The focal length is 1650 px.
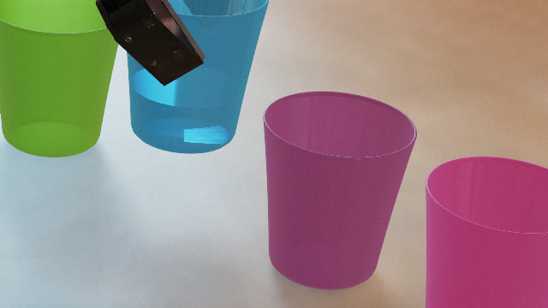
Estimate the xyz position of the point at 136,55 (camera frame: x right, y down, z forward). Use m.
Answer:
(-0.070, -0.050, 0.835)

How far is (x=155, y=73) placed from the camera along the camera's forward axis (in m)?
0.845

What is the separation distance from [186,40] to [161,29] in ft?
0.057

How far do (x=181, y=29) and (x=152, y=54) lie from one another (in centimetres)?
1.9

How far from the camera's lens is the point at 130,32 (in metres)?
0.825

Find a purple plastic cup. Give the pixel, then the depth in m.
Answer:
(341, 144), 0.885 m

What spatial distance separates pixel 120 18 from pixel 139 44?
1.7cm

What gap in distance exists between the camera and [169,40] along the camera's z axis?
82.9 cm

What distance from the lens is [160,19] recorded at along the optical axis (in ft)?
2.695

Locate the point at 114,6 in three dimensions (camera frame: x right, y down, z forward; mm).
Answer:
(-82, -75, 842)

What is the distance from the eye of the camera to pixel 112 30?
827 mm

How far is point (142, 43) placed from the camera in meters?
0.830

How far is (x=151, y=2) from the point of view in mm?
821

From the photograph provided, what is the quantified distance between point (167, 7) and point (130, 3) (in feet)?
0.070

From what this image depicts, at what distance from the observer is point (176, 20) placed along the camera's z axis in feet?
2.743
